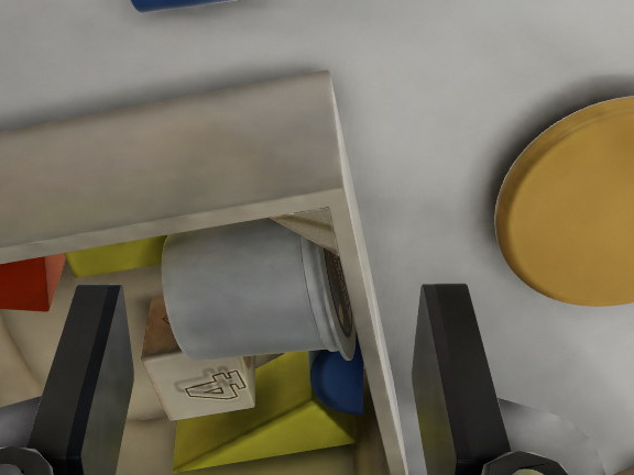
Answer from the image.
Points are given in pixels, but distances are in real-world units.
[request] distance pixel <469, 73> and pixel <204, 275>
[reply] 9.6 centimetres
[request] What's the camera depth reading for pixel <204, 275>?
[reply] 23.4 centimetres
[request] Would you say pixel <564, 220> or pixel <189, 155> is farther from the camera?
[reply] pixel <564, 220>
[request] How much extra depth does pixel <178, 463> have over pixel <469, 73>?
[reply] 5.3 centimetres
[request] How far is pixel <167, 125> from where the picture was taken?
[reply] 24.6 centimetres
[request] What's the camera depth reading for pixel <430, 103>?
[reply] 26.3 centimetres
